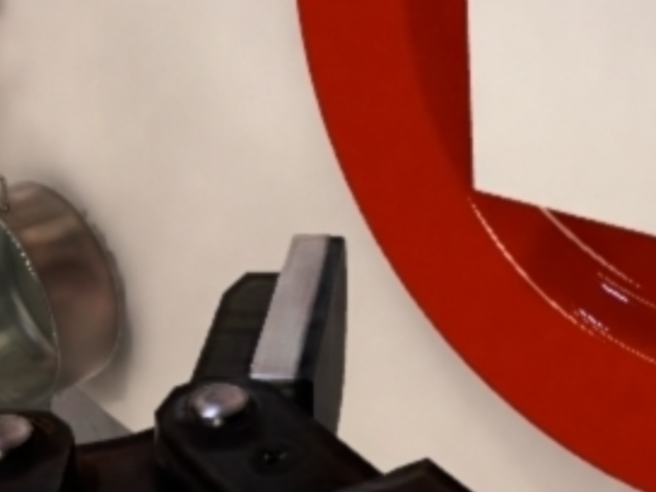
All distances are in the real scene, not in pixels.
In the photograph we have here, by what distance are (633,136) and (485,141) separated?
0.044 metres

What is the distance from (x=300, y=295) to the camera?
14.1cm

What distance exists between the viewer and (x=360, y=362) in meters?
0.443

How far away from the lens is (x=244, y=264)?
0.471m

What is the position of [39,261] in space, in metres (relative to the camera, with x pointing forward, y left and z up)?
(0.511, 0.113, -0.006)

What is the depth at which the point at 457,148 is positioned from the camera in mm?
356

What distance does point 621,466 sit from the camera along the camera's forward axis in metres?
0.340

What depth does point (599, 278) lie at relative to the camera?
0.344 meters

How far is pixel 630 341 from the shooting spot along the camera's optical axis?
1.095ft

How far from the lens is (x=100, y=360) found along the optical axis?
21.35 inches

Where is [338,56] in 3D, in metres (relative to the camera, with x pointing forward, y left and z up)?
(0.365, -0.003, 0.055)

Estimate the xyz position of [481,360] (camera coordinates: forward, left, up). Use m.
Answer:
(0.364, -0.044, -0.033)

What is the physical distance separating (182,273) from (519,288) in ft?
0.611

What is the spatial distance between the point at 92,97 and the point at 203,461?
409 mm

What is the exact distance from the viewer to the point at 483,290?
35.9 cm
